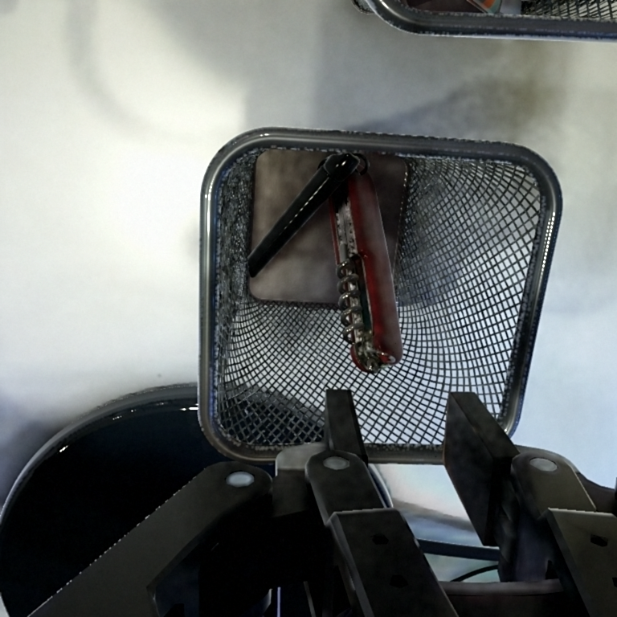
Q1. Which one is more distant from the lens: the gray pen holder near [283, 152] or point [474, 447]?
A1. The gray pen holder near [283, 152].

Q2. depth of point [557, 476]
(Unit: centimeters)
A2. 11.9 centimeters.

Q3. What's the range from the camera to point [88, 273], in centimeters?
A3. 27.7 centimeters.

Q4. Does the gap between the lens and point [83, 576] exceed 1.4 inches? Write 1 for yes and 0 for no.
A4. 1

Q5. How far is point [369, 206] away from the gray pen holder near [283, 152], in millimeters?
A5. 45 millimeters.

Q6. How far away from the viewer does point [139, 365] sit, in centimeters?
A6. 29.3 centimeters.

